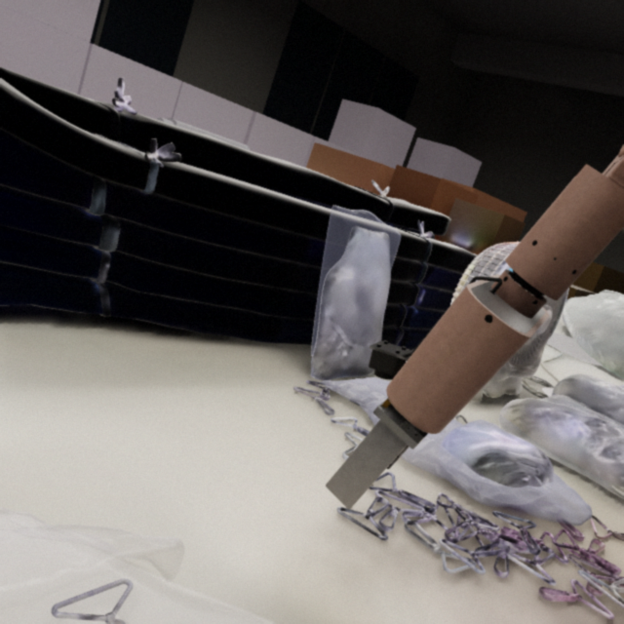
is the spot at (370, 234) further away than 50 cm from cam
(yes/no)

yes

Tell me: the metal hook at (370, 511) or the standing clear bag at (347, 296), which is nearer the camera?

the metal hook

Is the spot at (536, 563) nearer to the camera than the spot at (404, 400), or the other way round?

the spot at (404, 400)

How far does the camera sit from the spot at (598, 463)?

roughly 83.7 cm

